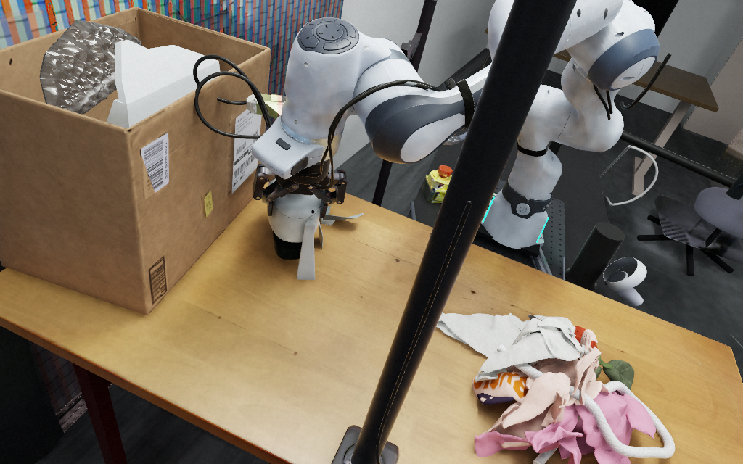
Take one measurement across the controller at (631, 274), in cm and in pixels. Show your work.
True size ~ 9.2 cm
Endpoints: (618, 293), (640, 262)
Size in the image = sqrt((640 - 618)**2 + (293 - 262)**2) = 38 px
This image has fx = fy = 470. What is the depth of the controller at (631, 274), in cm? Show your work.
Depth = focal length * true size / size in the image = 470 * 9.2 / 38 = 113.8 cm
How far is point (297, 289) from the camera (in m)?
0.826
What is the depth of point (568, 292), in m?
0.975
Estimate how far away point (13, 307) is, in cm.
68.5
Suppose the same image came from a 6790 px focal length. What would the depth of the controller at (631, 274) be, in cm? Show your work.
Depth = focal length * true size / size in the image = 6790 * 9.2 / 38 = 1643.9 cm
